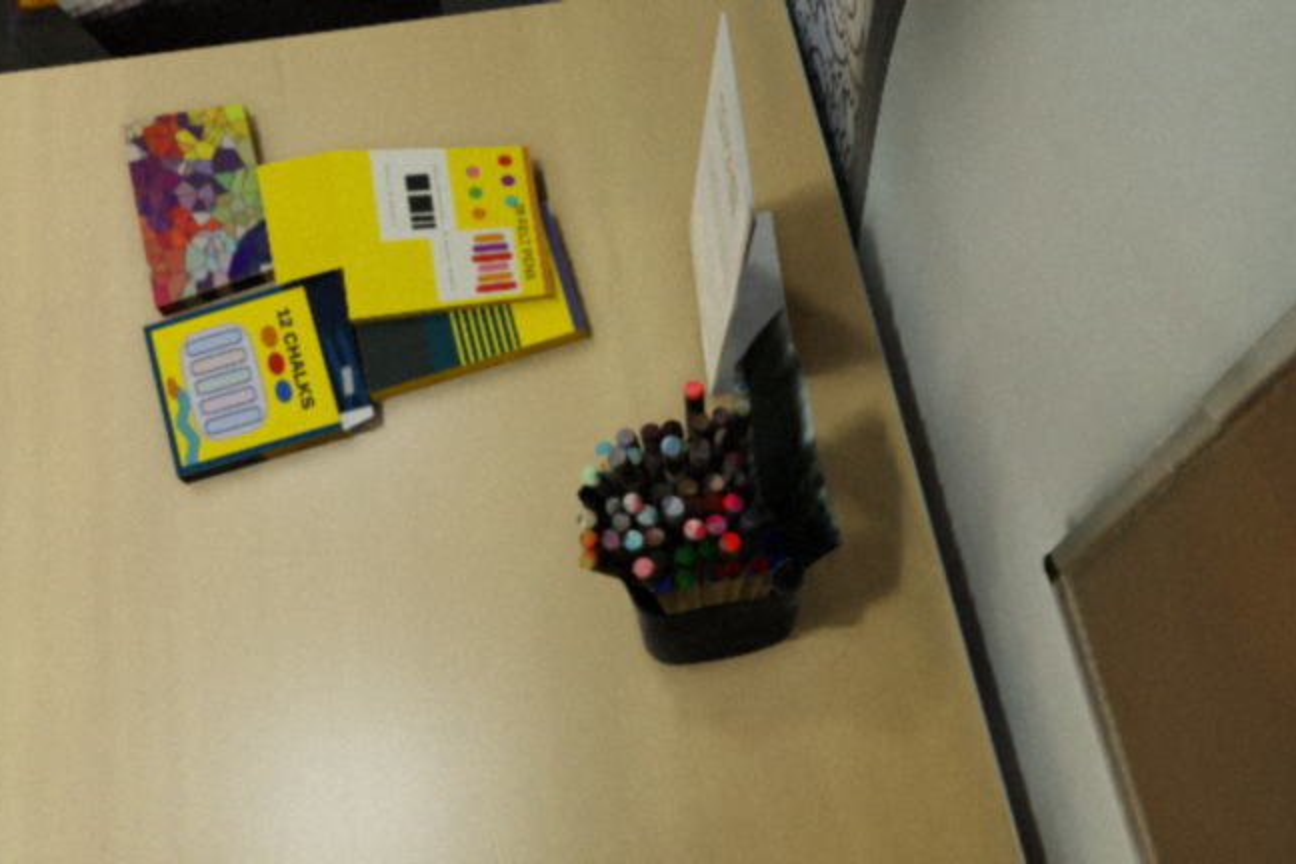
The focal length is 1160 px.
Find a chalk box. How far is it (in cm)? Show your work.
Location: (259, 369)
Opposite edges: (160, 405), (355, 349)
Size in the image = sqrt((355 - 160)**2 + (405 - 349)**2) = 203 px
True size ~ 16.7 cm
Depth = focal length * true size / size in the image = 1160 * 16.7 / 203 = 95.4 cm
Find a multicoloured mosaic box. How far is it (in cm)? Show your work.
Location: (195, 157)
Opposite edges: (138, 219), (261, 196)
Size in the image = sqrt((261 - 138)**2 + (219 - 196)**2) = 125 px
True size ~ 10.9 cm
Depth = focal length * true size / size in the image = 1160 * 10.9 / 125 = 101.2 cm
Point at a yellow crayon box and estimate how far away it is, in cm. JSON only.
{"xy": [411, 363], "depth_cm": 99.5}
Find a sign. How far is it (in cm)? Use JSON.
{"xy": [739, 249], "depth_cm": 81.6}
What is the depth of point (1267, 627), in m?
0.534
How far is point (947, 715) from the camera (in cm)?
91.3
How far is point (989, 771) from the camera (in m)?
0.897
